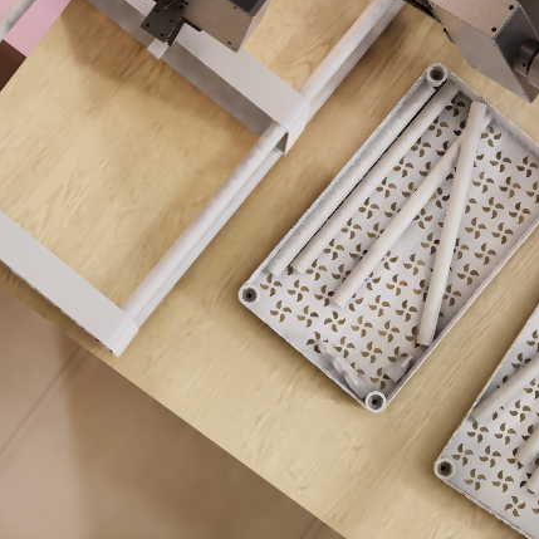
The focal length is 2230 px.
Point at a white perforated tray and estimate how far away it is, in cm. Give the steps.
Location: (518, 148)
Opposite edges: (305, 356), (506, 118)
Apparent size = √((506 − 305)² + (356 − 118)²) = 312 px
True size ≈ 33.5 cm
Distance = focal length × true size / apparent size = 2230 × 33.5 / 312 = 239.4 cm
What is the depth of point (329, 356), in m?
2.37
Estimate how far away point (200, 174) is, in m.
2.39
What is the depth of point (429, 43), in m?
2.42
